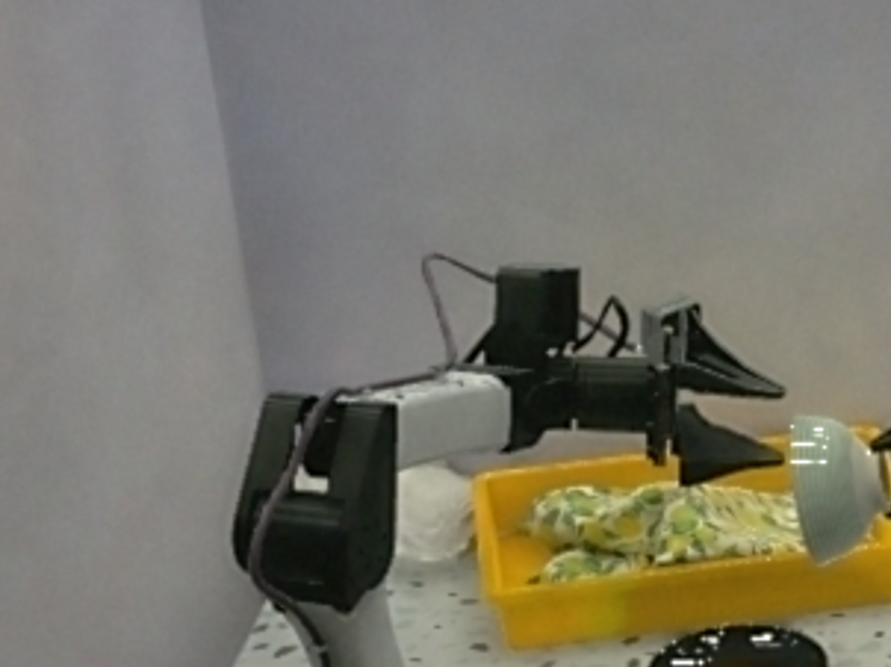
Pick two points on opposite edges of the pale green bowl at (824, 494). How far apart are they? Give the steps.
True span ≈ 9.8 cm
Opposite edges: (840, 424), (840, 557)
Apparent span = 557 - 424 = 133 px
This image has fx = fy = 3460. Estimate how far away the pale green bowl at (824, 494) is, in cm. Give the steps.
Distance from the camera = focal length · true span / apparent span = 3460 · 9.8 / 133 = 254.9 cm
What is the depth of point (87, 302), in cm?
271.3
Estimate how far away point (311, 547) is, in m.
2.28
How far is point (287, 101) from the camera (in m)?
3.04
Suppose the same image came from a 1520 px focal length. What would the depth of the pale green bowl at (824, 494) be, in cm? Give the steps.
Distance from the camera = focal length · true span / apparent span = 1520 · 9.8 / 133 = 112.0 cm
